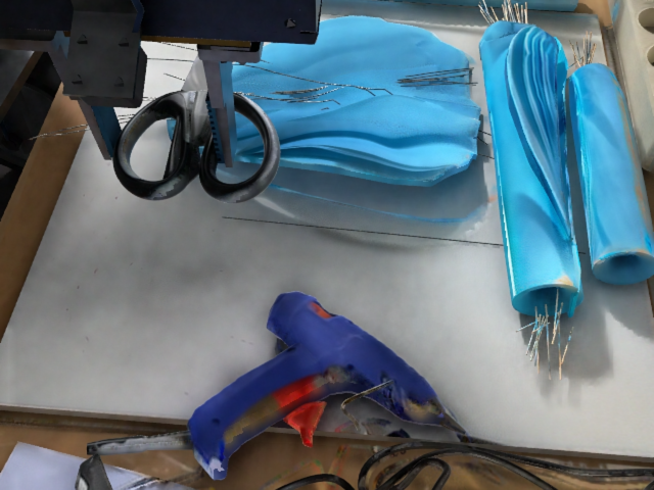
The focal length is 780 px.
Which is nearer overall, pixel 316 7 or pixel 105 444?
pixel 316 7

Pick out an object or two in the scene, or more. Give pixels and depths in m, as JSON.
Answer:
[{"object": "short blue roll", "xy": [614, 188], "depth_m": 0.495}, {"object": "blue glue gun", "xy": [309, 364], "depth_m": 0.434}, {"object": "black scissors", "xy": [187, 102], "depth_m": 0.415}]

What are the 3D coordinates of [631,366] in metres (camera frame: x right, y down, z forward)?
(0.178, 0.072, 0.458)

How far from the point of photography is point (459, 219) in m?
0.525

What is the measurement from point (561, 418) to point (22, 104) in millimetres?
585

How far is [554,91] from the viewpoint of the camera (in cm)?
51.9

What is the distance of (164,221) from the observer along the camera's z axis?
1.719ft

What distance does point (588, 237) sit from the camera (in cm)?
49.8

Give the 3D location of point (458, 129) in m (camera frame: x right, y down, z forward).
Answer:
(0.093, -0.082, 0.555)

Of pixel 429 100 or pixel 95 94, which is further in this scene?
pixel 429 100

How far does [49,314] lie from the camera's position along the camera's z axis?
1.571 ft

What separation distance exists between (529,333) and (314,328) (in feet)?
0.434

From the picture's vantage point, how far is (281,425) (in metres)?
0.435

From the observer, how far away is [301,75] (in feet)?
1.960

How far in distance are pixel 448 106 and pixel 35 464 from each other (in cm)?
36.7

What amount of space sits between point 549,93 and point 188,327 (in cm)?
27.9

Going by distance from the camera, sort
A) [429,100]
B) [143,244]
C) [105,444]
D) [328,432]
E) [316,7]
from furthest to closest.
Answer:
[429,100] → [143,244] → [328,432] → [105,444] → [316,7]

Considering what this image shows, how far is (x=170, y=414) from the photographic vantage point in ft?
1.440
